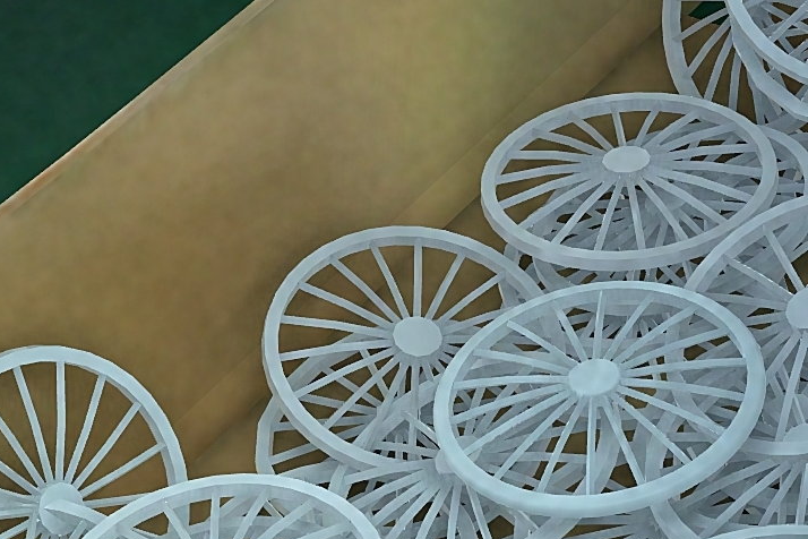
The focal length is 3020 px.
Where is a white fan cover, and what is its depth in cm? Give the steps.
Position in the image: (603, 390)
Endpoints: (434, 426), (764, 371)
Apparent size = √((764 - 434)² + (426 - 371)²) = 335 px
True size ≈ 5.2 cm
Distance = focal length · true size / apparent size = 3020 · 5.2 / 335 = 46.9 cm
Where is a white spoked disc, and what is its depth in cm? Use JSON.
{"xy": [412, 342], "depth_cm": 50.7}
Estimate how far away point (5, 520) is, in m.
0.494
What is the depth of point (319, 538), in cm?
44.6
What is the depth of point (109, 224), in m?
0.489
